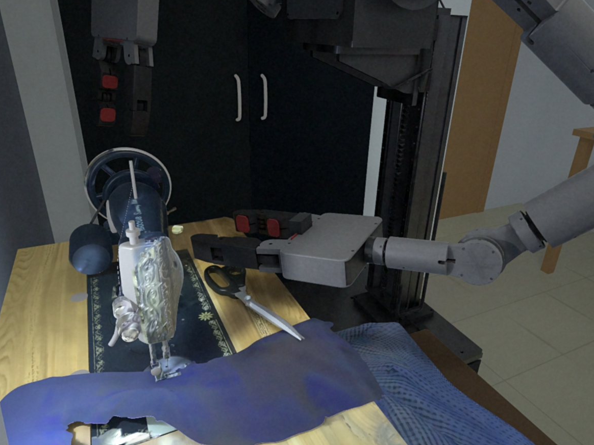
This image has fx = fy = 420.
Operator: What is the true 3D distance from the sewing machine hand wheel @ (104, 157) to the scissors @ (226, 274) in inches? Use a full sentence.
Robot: The straight-line distance between the sewing machine hand wheel @ (104, 157) and the scissors @ (226, 274) is 11.1 inches.
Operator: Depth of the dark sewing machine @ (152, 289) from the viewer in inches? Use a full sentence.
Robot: The z-distance from the camera to the dark sewing machine @ (152, 289) is 18.8 inches.
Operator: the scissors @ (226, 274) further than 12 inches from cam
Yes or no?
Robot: yes
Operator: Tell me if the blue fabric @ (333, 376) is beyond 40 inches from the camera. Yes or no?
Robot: no
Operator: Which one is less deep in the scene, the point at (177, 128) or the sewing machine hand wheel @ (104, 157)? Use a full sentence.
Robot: In this photo, of the point at (177, 128) and the sewing machine hand wheel @ (104, 157), the one closer to the camera is the sewing machine hand wheel @ (104, 157).
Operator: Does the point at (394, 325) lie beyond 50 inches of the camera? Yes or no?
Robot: no
